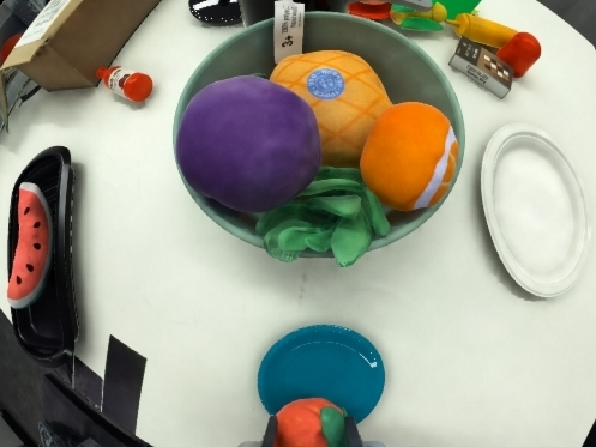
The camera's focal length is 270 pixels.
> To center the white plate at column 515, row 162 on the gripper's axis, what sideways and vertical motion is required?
The gripper should go 20.8 cm right and 20.5 cm up.
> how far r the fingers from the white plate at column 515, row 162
Estimated at 29.6 cm.
